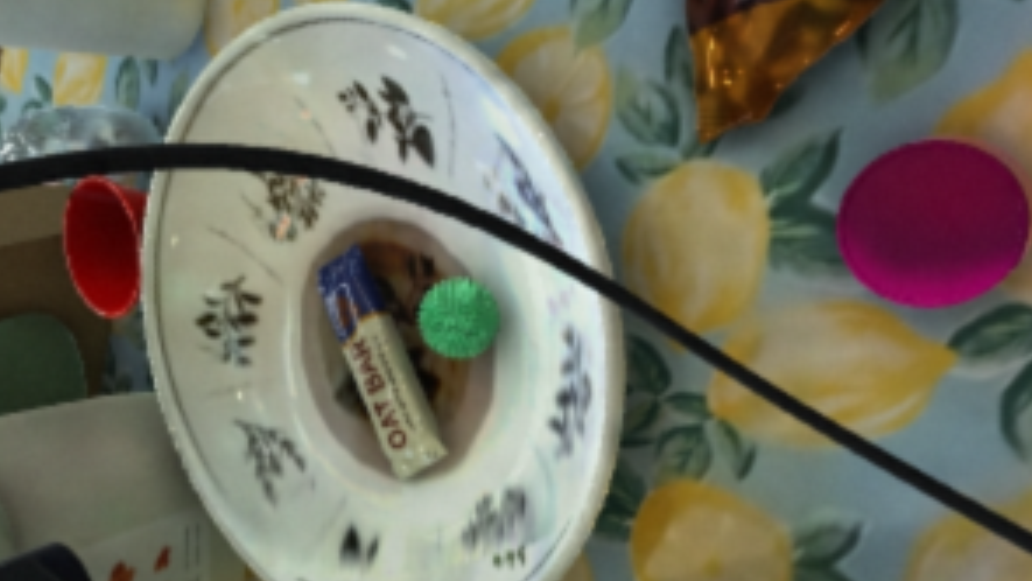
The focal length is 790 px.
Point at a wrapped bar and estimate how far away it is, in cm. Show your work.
Position in the image: (369, 316)
Opposite edges: (335, 257), (423, 468)
Apparent span = sqrt((423 - 335)^2 + (468 - 257)^2) = 229 px
Actual span: about 13.3 cm
Distance = focal length * actual span / apparent span = 790 * 13.3 / 229 = 45.9 cm
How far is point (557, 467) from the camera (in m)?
0.373
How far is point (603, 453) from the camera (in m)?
0.320
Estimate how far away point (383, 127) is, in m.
0.424
